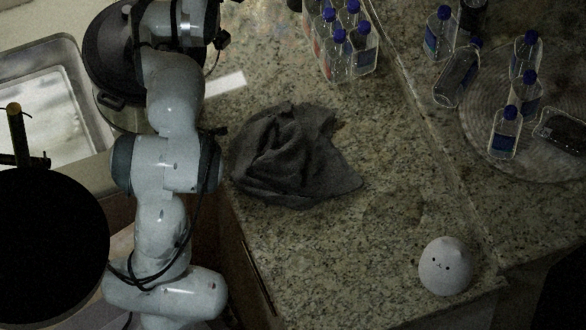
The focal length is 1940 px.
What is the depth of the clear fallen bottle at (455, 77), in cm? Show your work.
Real span ≈ 16.6 cm
Endpoints: (439, 104), (475, 44)
Apparent span = √((475 - 439)² + (104 - 44)²) = 70 px
Distance = focal length × real span / apparent span = 1940 × 16.6 / 70 = 460.1 cm
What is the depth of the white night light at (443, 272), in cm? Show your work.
Real span ≈ 13.9 cm
Endpoints: (433, 293), (460, 239)
Apparent span = √((460 - 433)² + (293 - 239)²) = 60 px
Distance = focal length × real span / apparent span = 1940 × 13.9 / 60 = 449.4 cm
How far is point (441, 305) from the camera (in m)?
4.33
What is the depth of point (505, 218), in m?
4.30
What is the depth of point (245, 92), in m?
4.57
